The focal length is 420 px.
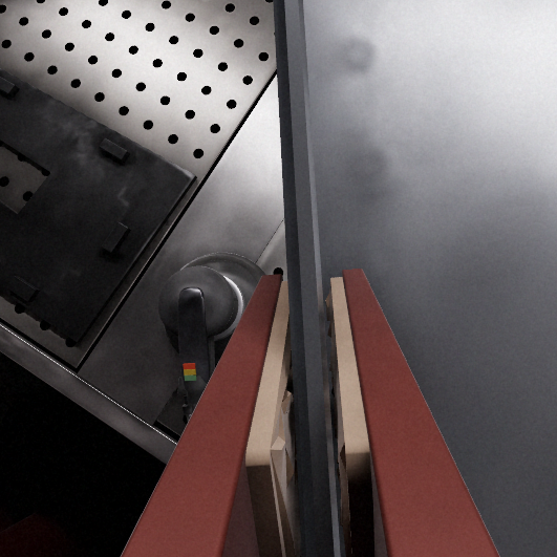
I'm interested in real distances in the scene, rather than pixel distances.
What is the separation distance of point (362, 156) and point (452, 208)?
0.022 metres

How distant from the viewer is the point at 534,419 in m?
0.075

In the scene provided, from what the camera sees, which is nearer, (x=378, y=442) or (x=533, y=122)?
(x=378, y=442)

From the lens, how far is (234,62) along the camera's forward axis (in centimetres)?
49.2

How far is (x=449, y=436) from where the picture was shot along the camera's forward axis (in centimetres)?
7.7

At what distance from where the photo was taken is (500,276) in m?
0.080

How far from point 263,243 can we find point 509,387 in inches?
15.09

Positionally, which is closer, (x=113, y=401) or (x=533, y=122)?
(x=533, y=122)

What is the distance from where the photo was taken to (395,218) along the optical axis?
0.279 feet

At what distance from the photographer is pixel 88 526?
880 mm

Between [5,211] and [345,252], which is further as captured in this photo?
[5,211]

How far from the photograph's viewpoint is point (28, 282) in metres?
0.476

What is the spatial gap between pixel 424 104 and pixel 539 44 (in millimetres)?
30

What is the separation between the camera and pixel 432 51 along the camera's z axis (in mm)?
90

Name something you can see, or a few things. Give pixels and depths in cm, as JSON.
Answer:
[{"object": "dark grey fixture plate", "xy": [84, 204], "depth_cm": 48.1}]

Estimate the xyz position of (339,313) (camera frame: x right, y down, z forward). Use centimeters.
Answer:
(0.8, 0.5, 5.6)

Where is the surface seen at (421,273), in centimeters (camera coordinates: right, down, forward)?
(3.0, -0.1, 8.2)

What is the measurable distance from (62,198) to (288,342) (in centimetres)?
50.4
